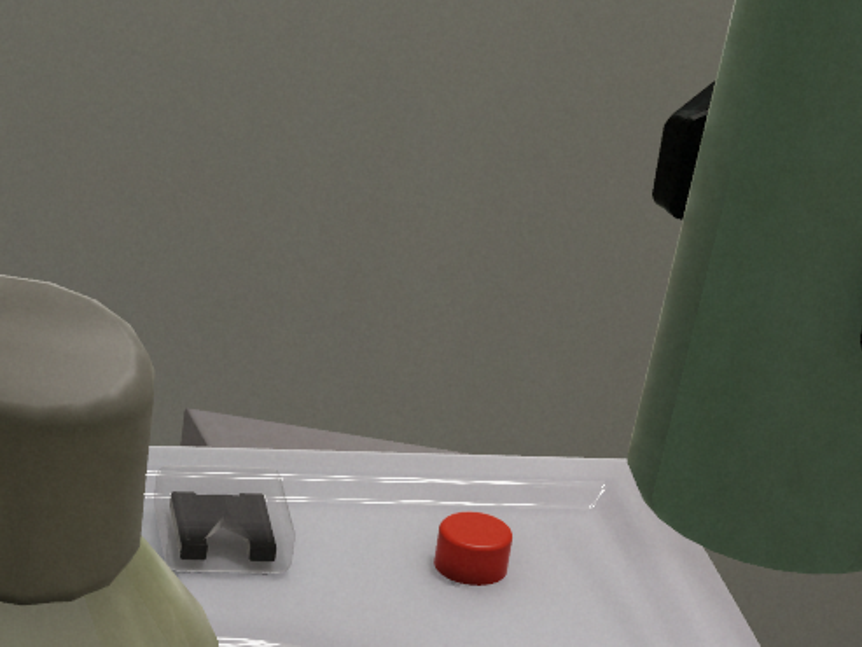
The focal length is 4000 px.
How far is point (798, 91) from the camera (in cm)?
50.2
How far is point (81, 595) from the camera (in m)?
0.39
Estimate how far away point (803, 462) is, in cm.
51.8
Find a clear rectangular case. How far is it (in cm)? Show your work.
Location: (221, 537)
Endpoints: (155, 517), (291, 520)
Apparent size = √((291 - 155)² + (520 - 517)²) = 136 px
Actual size ≈ 5.2 cm
Distance = focal length × actual size / apparent size = 4000 × 5.2 / 136 = 152.9 cm
